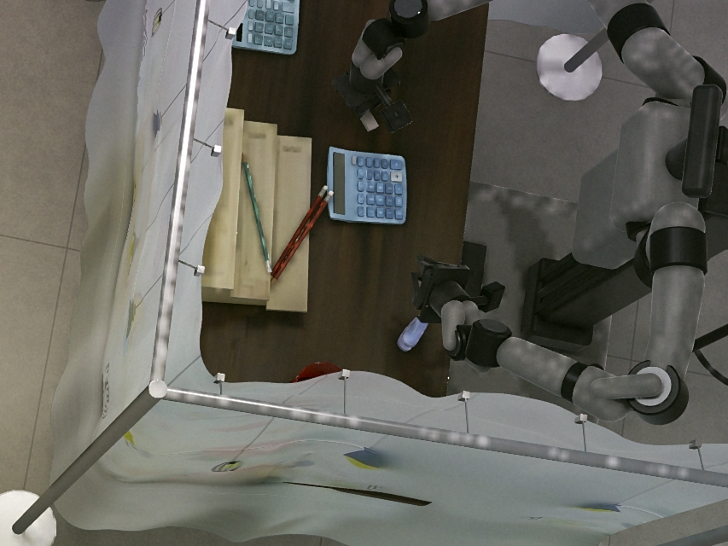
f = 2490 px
What's the camera's distance to the light wooden tiered shelf at pixel 274,177? (in meters) No need to be exact. Answer: Roughly 4.2 meters
What's the camera's distance to the red pencil at pixel 292,240? (in meters) No need to be exact. Answer: Roughly 4.2 meters
What's the camera's distance to the surface at 672,376? (in meters) No need to be exact. Answer: Roughly 3.7 meters
What's the camera's distance to the surface at 261,245? (in meters) No need to be exact. Answer: Roughly 4.2 meters
What's the camera's distance to the lilac mini stapler at pixel 412,338? (in meters) No need to be exact. Answer: Roughly 4.3 meters
What's the camera's distance to the blue calculator at pixel 366,178? (in meters) No need to be exact. Answer: Roughly 4.3 meters
Do you think the teal green pencil at pixel 265,257 or the surface at 59,305 is closer to the camera? Answer: The teal green pencil at pixel 265,257
What's nearer the camera in this picture, the surface at 318,278 or the surface at 51,173? Answer: The surface at 318,278
